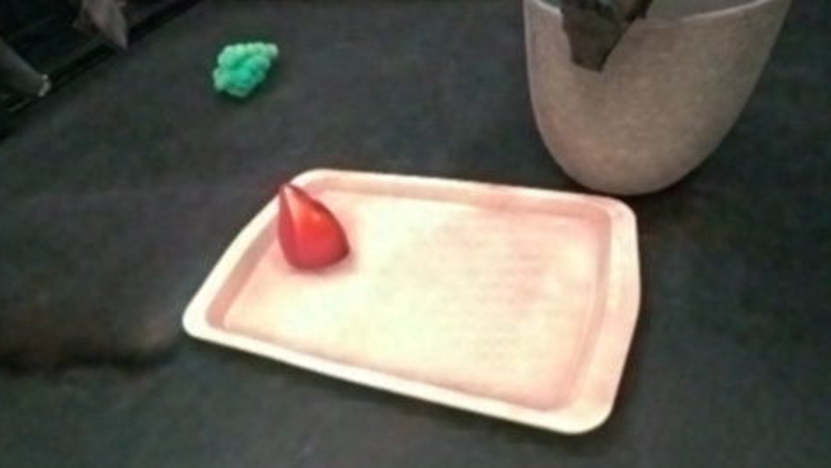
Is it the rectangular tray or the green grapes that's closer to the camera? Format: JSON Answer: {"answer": "rectangular tray"}
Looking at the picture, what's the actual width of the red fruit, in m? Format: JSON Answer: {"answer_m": 0.035}
